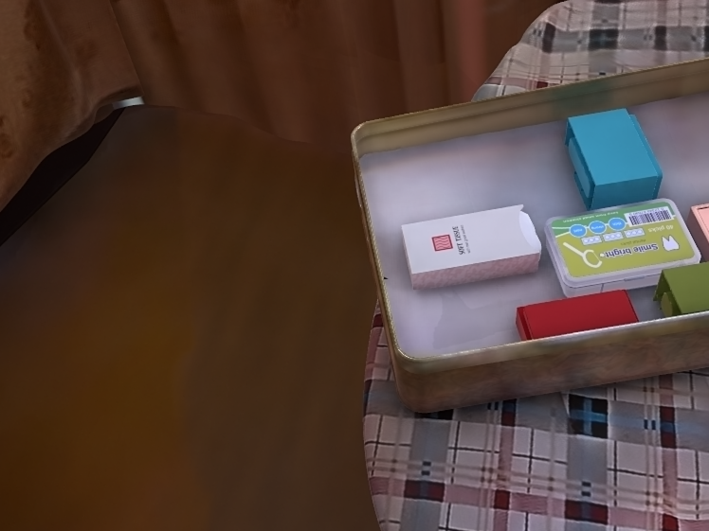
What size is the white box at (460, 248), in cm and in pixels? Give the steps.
True size ≈ 8.3 cm
Opposite edges: (406, 258), (537, 236)
Apparent size = sqrt((537 - 406)^2 + (258 - 236)^2) = 133 px
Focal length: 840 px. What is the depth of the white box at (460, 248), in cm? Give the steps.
Depth = focal length * true size / apparent size = 840 * 8.3 / 133 = 52.4 cm
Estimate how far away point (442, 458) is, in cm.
47.4
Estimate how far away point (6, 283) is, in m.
1.41
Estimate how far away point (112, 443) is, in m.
1.17
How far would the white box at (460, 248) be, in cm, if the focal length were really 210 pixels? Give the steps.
Depth = focal length * true size / apparent size = 210 * 8.3 / 133 = 13.1 cm
